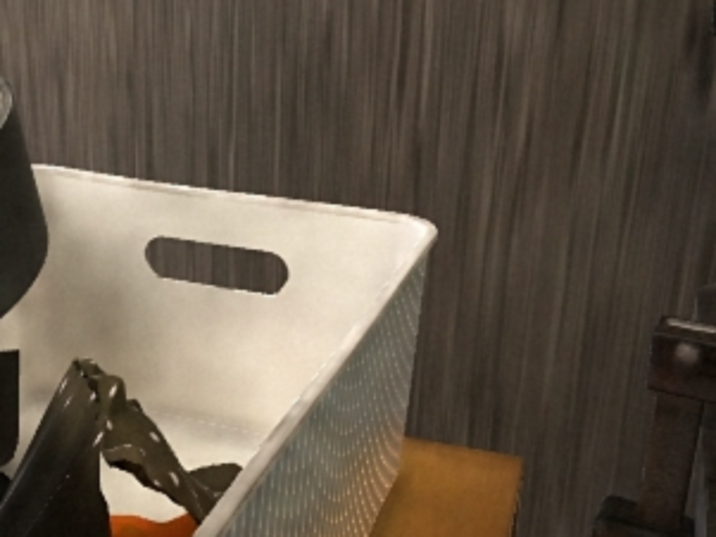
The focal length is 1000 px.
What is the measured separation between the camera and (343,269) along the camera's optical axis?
61.3 cm

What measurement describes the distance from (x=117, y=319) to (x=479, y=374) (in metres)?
0.322

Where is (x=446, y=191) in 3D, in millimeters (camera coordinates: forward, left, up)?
(805, -70, 63)

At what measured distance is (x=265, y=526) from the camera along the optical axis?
0.354 m

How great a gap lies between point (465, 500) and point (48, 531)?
294 millimetres

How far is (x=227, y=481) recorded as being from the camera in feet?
1.744

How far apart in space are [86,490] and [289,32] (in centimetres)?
50.1

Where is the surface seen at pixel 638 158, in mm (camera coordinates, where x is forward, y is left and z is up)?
(737, -204, 81)

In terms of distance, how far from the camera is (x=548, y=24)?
28.76 inches

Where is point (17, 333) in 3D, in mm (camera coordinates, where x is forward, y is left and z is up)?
(669, 231, -44)

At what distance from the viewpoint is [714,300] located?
521 mm

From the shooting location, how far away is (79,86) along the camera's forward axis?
3.007 ft

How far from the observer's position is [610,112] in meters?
0.734

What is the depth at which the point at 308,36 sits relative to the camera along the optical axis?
2.653ft

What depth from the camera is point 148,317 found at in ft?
2.179
